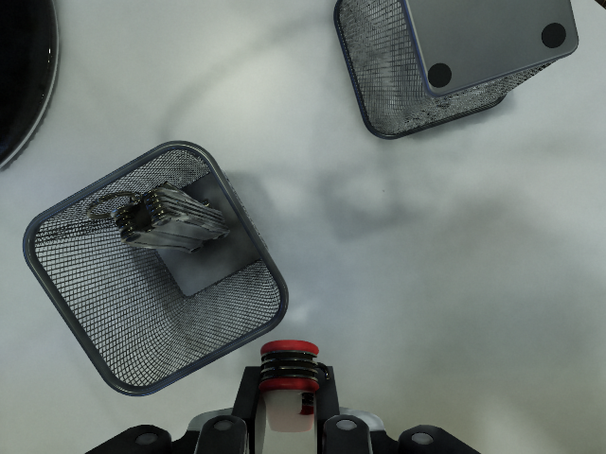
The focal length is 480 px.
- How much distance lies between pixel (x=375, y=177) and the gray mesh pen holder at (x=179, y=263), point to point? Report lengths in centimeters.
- around 14.5 cm
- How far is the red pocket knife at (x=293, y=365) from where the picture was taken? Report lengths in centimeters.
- around 15.0 cm
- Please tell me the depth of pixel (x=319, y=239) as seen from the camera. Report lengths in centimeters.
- around 33.0 cm
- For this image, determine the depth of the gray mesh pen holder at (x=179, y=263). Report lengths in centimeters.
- around 33.0 cm
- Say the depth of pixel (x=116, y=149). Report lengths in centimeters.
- around 32.0 cm
